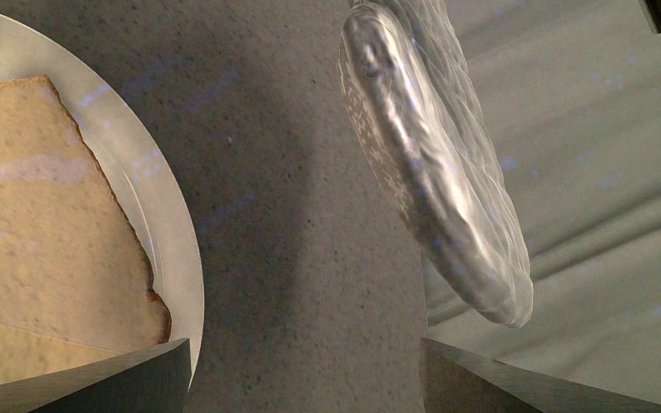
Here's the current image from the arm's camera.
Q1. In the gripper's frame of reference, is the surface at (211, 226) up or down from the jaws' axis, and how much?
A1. Down by 4.2 cm.

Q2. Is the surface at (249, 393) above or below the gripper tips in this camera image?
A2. Below.

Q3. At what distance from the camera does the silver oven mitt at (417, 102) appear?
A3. About 18.1 cm.

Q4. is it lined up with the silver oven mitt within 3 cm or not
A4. No.

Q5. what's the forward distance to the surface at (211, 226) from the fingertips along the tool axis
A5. About 21.0 cm.

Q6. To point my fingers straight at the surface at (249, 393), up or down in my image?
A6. Down.

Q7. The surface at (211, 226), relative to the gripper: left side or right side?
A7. Left.

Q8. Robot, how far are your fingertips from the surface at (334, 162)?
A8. About 37.3 cm.

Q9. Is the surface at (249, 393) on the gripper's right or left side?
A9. Left.

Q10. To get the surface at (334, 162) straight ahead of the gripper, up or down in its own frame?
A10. Down.

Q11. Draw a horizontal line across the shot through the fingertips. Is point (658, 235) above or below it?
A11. Above.

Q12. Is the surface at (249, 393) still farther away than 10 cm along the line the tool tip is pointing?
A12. Yes.

